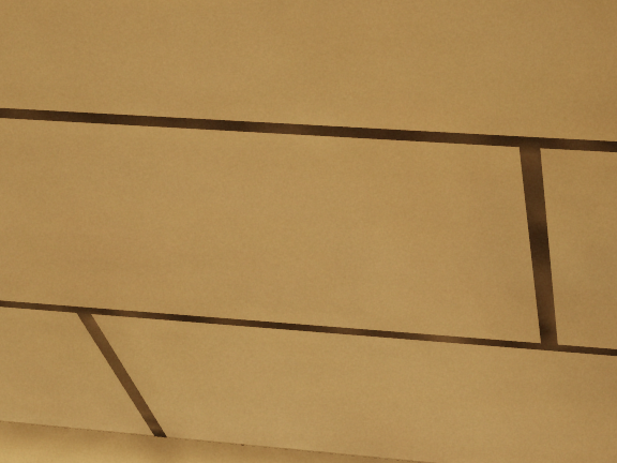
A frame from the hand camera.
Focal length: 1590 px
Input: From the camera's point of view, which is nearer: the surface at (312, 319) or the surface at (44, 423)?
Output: surface at (312, 319)
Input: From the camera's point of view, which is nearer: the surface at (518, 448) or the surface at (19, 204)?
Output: surface at (19, 204)
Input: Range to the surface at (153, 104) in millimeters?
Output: 132
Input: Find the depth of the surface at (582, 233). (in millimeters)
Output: 138
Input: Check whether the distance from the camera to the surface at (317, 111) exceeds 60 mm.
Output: yes
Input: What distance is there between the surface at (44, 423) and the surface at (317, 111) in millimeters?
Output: 90
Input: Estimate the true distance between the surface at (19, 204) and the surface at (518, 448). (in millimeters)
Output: 67
